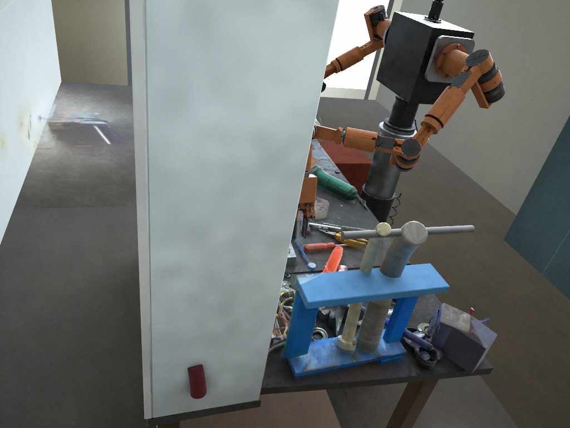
How much distance separates the camera from the spot at pixel x=541, y=411? Reply in plain English.
The camera sees the spot at pixel x=541, y=411 at a depth of 7.6 ft.
Distance to the spot at pixel x=123, y=345 exceeds distance to the dark dish near x=425, y=356 by how much? Reply in plain English.
The camera's distance to the spot at pixel x=123, y=345 is greater than its distance to the dark dish near x=425, y=356 by 3.8 ft.
Measure the straight-line distance from the dark red cylinder near x=196, y=371 to the dark dish near x=425, y=356. Reply in plain English.
From the dark red cylinder near x=196, y=371 to the dark dish near x=425, y=356 it is 2.0 ft.
Which is the more faraway one, the spot at pixel x=395, y=301 or the dark red cylinder near x=196, y=371? Reply in plain English.
Of the spot at pixel x=395, y=301 and the dark red cylinder near x=196, y=371, the one farther from the camera is the spot at pixel x=395, y=301.
Would you say the spot at pixel x=273, y=423 is behind the spot at pixel x=63, y=307, depth-wise, from the camera's view? Write 1 for yes and 0 for no.
0
Which one's further back, the spot at pixel x=308, y=248 or the spot at pixel x=377, y=339? Reply in plain English.
Between the spot at pixel x=377, y=339 and the spot at pixel x=308, y=248, the one that lies farther from the camera is the spot at pixel x=308, y=248.
